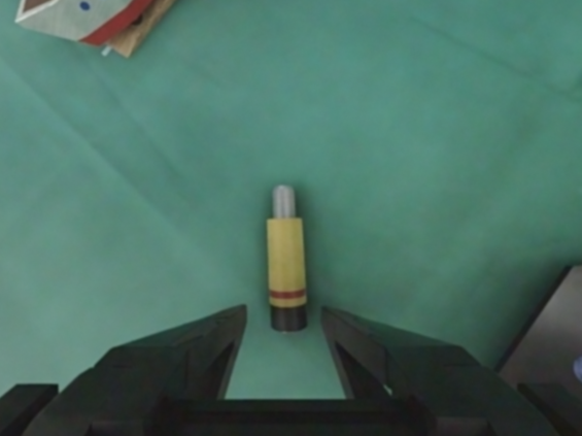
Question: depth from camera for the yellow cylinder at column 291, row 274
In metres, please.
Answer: 0.133

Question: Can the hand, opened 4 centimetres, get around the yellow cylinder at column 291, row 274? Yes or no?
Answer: yes

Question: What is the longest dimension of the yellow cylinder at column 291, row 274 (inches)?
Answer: 3.3

